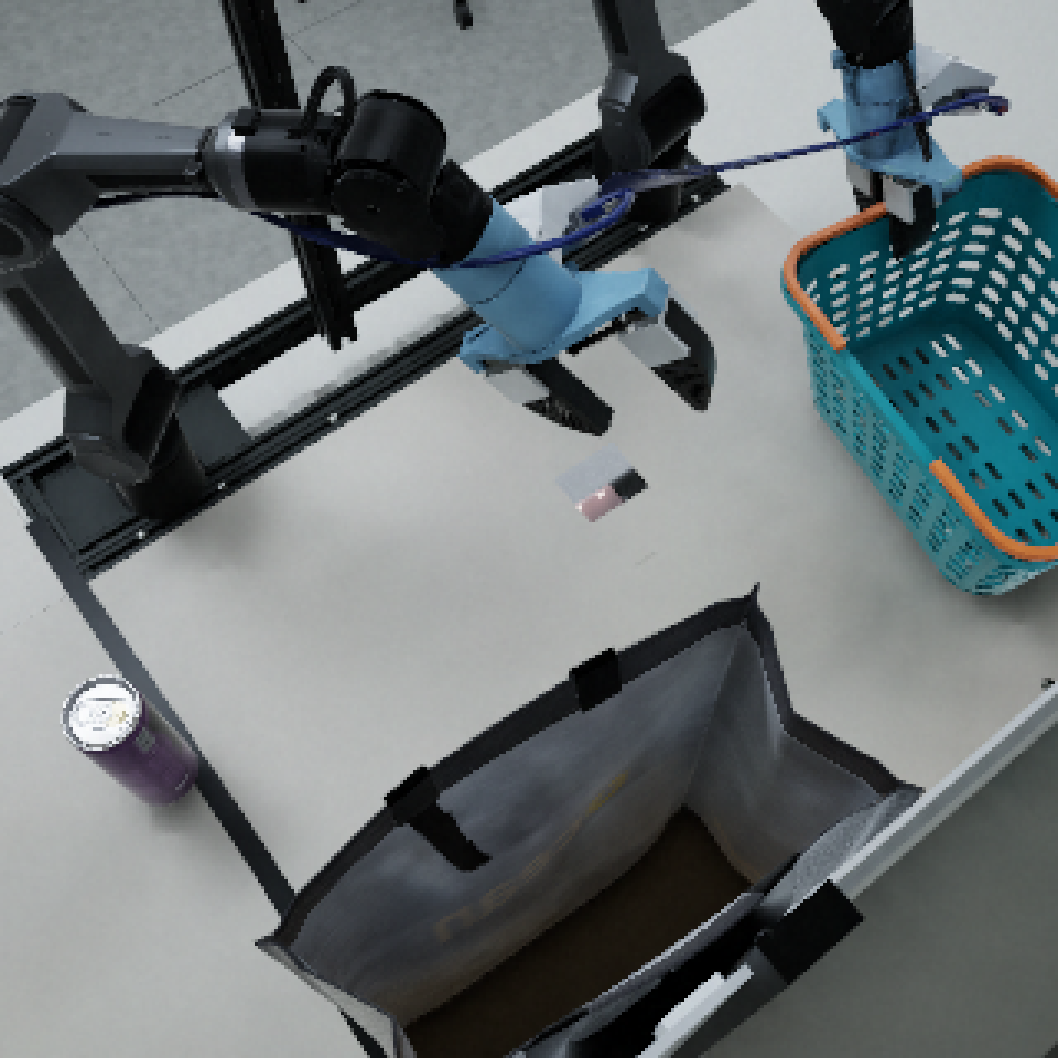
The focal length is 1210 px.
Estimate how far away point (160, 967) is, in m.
0.92
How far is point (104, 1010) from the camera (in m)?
0.90
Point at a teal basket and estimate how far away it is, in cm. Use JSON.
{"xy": [848, 368], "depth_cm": 97.2}
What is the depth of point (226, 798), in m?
0.98
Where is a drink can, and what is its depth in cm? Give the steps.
Position in the image: (147, 772)
Endpoints: (102, 770), (158, 714)
Span in pixels = √((158 - 102)² + (770 - 714)²) = 79 px
Physical span ≈ 5.4 cm
Distance = focal length · physical span / span in pixels = 1210 · 5.4 / 79 = 82.7 cm
